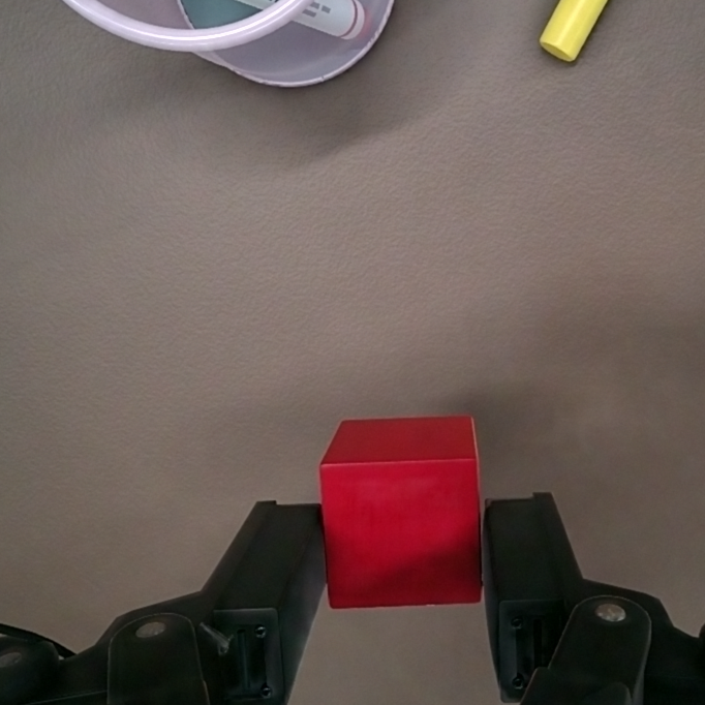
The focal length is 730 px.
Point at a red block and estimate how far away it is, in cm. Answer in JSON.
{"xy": [389, 520], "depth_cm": 16.0}
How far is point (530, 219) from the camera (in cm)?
27.5
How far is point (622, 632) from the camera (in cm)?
10.6
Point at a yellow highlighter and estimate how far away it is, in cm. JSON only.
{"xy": [582, 11], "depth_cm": 24.8}
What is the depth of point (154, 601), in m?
0.307
